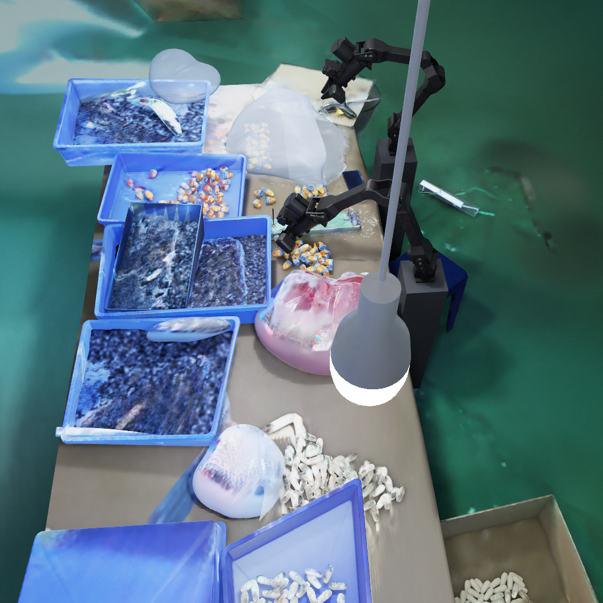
the pale plastic bag near (x=237, y=469) how wide
In cm, please. 23 cm
Need the closer of the pale plastic bag near (x=237, y=469) and the open box near (x=566, y=554) to the camera. the pale plastic bag
Give me the depth of the large translucent plastic bag near (x=268, y=123). In cm, please. 248 cm
